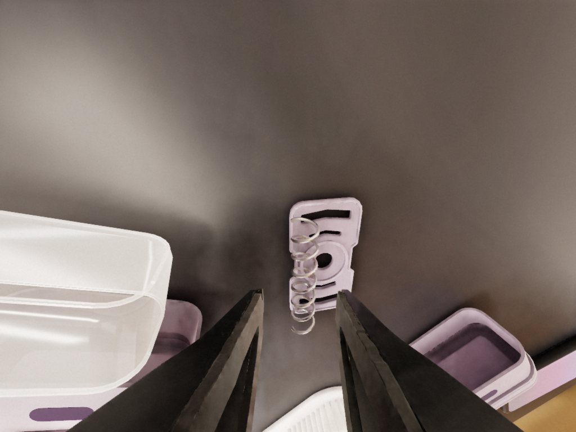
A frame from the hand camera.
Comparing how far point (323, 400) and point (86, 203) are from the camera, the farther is point (323, 400).
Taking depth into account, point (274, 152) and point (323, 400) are 17.5 cm apart.
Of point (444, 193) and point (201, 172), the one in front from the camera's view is point (201, 172).
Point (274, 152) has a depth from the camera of 9.2 cm.
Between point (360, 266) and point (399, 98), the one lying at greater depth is point (360, 266).
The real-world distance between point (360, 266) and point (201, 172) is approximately 9.3 cm.
